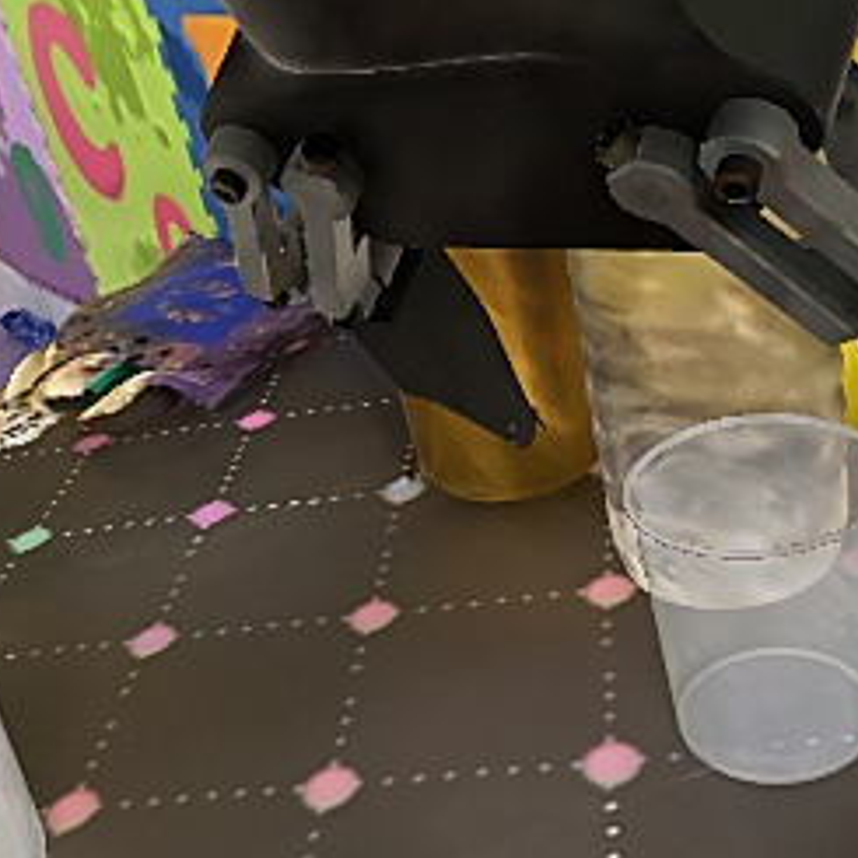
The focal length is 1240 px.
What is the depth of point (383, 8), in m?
0.129
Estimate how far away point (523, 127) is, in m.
0.156
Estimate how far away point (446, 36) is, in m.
0.132
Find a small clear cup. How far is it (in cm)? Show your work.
Location: (719, 523)
Opposite edges: (759, 414), (759, 784)
Apparent span = 784 - 414 = 370 px
Actual span ≈ 8.6 cm
Depth = focal length × actual span / apparent span = 1240 × 8.6 / 370 = 28.8 cm
